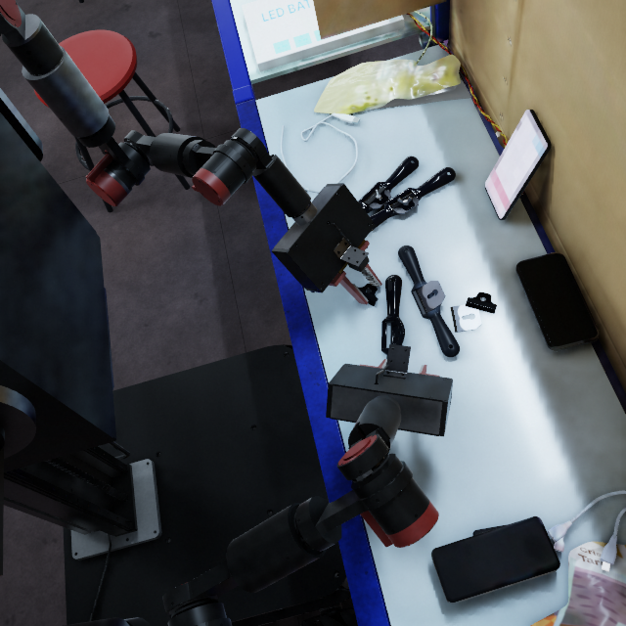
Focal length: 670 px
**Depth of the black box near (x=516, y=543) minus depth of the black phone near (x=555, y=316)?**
-15.3 centimeters.

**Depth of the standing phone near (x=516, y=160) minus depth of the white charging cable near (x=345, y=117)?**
-21.8 centimeters.

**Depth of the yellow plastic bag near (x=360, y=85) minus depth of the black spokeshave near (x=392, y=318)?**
22.0 centimeters.

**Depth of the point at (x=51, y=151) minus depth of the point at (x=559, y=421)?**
149.9 centimeters.

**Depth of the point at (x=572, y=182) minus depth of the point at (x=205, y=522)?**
-46.8 centimeters.

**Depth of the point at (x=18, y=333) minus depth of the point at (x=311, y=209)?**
-36.0 centimeters.

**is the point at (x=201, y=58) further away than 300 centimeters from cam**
No.

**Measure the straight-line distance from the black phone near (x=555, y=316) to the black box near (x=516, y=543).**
33.5 centimeters.

